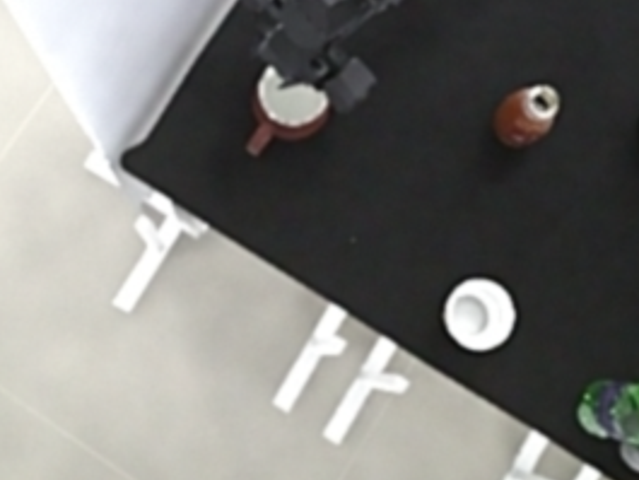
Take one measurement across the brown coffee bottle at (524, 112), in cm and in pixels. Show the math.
Real size ≈ 5.8 cm
Endpoints: (509, 96), (544, 132)
Apparent size = √((544 − 509)² + (132 − 96)²) = 50 px
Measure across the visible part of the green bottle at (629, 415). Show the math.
Real size ≈ 5.8 cm
Endpoints: (628, 440), (632, 383)
Apparent size = √((632 − 628)² + (440 − 383)²) = 57 px
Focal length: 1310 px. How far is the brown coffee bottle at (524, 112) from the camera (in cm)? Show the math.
Depth = focal length × real size / apparent size = 1310 × 5.8 / 50 = 152.0 cm
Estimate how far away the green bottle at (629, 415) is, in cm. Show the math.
Depth = focal length × real size / apparent size = 1310 × 5.8 / 57 = 133.3 cm
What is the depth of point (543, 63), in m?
1.628
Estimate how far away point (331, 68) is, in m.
1.443
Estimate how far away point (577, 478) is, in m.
2.240
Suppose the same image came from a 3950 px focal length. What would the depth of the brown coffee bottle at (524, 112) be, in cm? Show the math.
Depth = focal length × real size / apparent size = 3950 × 5.8 / 50 = 458.2 cm
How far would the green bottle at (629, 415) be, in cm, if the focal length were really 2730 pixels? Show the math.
Depth = focal length × real size / apparent size = 2730 × 5.8 / 57 = 277.8 cm
